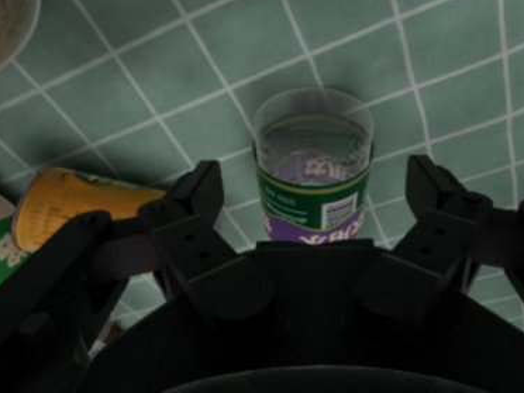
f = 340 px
[request] Which of the spot at pixel x=506, y=124 and the spot at pixel x=175, y=51 has the smaller distance to the fingertips? Reply in plain English.
[reply] It's the spot at pixel x=175, y=51.
[request] how much left or right till im lined up with the spot at pixel x=520, y=150
Reply in plain English.
[reply] That's 12.9cm right.
[request] Along the approach axis only, how far from the fingertips to the spot at pixel x=520, y=150? Reply in plain English.
[reply] That'd be 5.8cm.
